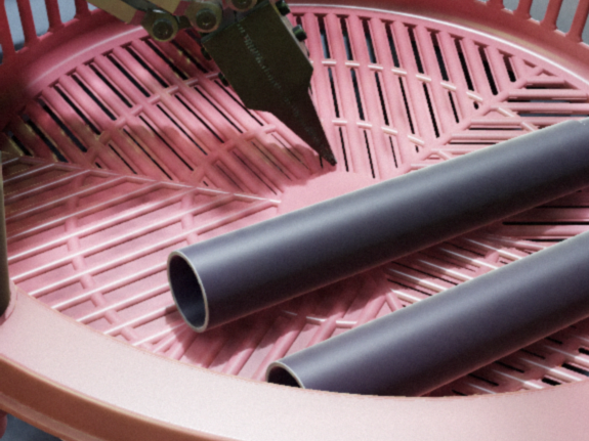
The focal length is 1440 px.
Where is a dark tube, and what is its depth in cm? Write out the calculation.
Location: (335, 233)
Endpoints: (385, 180), (410, 253)
Size in the image = √((410 - 385)² + (253 - 180)²) = 77 px
Physical size ≈ 2.3 cm
Distance from the camera = focal length × physical size / size in the image = 1440 × 2.3 / 77 = 43.0 cm
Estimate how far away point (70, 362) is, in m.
0.309
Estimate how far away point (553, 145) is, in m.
0.451
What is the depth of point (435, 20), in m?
0.542
